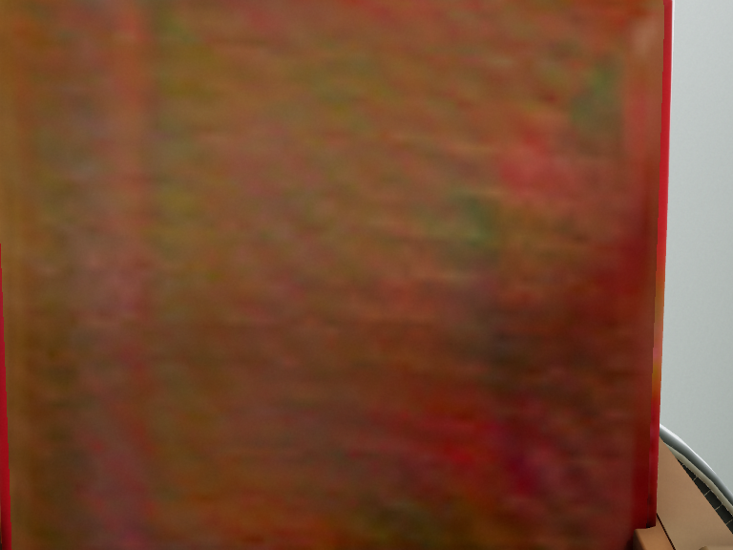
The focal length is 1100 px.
<question>Give the depth of the surface at (270, 351) relative to the camera. [cm] Just the number.</question>
<answer>10.9</answer>
<question>How far away from the viewer does the surface at (468, 102) sit (cm)? Just the number.</question>
<answer>10.7</answer>
<question>Estimate, in the real 3D scene, the distance from the surface at (291, 496) to the surface at (304, 233). [cm] Just the number.</question>
<answer>2.7</answer>
